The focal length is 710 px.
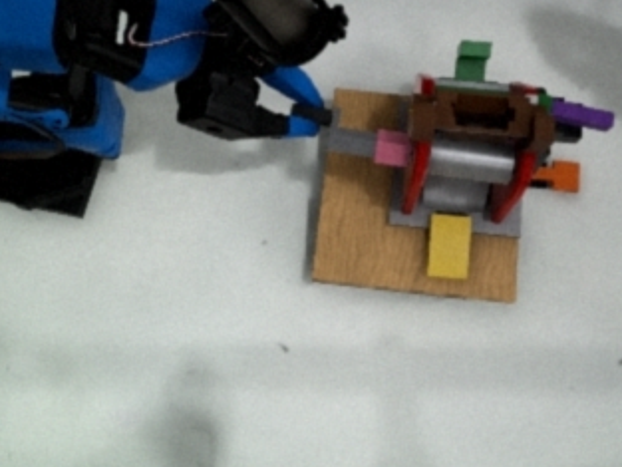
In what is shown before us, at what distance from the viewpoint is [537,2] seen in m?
0.59

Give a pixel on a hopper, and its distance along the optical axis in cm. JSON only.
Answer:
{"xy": [483, 110], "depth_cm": 42.7}

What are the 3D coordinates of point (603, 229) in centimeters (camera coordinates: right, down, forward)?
(22.3, -0.3, 53.8)

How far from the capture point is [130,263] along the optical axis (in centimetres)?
54.1

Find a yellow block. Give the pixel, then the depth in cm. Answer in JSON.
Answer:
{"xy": [448, 247], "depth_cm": 49.7}

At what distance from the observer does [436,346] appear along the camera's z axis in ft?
1.70

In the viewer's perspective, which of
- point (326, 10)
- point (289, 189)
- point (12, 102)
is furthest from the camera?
point (289, 189)

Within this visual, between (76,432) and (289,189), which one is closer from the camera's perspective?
(76,432)

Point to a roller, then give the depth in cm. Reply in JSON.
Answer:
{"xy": [481, 155], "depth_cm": 43.8}

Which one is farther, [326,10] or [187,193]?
[187,193]

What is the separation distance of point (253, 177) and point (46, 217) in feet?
0.53

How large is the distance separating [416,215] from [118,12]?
0.24 metres

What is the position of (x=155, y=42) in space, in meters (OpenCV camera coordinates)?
(-0.081, -0.100, 0.371)

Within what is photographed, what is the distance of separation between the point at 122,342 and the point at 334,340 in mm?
155

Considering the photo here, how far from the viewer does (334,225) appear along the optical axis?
0.51 meters

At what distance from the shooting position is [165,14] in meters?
0.38

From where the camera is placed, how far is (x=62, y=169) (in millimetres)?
532

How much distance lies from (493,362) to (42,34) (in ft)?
1.20

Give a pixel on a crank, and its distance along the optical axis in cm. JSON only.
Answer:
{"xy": [324, 116], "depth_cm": 47.0}

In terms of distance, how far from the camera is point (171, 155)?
1.847 ft

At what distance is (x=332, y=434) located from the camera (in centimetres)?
50.4

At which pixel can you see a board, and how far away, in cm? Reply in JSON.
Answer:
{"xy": [402, 263], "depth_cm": 50.4}
